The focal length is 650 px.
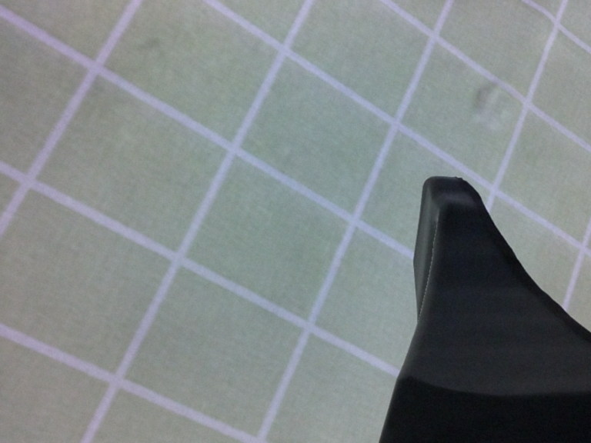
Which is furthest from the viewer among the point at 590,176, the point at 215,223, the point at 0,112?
the point at 590,176

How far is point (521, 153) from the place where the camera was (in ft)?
0.826

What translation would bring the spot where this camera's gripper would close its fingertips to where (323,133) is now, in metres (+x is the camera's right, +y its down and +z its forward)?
(-0.033, -0.029, 0.098)

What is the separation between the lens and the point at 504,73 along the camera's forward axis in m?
0.252

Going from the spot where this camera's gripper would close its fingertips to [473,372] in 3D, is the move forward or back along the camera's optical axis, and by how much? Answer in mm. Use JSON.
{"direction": "back", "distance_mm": 66}

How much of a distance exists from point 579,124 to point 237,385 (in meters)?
0.174

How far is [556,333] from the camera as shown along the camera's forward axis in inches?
2.51

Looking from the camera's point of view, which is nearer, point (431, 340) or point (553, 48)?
point (431, 340)

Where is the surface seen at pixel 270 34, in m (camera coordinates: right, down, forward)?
(-0.008, -0.062, 0.216)

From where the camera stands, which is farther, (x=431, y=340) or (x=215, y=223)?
(x=215, y=223)

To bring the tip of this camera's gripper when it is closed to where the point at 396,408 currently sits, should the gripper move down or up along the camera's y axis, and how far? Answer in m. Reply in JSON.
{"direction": "down", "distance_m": 0.016}

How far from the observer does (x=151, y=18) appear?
0.200 meters

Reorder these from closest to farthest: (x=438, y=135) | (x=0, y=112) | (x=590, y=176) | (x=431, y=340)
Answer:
(x=431, y=340) < (x=0, y=112) < (x=438, y=135) < (x=590, y=176)

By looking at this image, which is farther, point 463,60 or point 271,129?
point 463,60

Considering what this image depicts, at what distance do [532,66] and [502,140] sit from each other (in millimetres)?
35

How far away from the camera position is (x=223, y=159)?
0.670 ft

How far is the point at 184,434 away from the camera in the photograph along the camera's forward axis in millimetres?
190

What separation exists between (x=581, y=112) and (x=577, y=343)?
23.1cm

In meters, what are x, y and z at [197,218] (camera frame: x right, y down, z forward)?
(-0.030, -0.001, 0.199)

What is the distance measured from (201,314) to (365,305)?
56 mm

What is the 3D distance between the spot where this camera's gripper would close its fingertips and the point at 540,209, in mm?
142

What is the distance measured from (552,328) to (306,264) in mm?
148

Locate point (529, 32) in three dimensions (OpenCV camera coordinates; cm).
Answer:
(9.3, -7.5, 25.9)

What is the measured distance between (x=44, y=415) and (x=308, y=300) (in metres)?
0.084

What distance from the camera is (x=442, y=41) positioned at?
24.3 centimetres

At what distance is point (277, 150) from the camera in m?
0.212

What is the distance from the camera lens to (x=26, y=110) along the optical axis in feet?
0.601
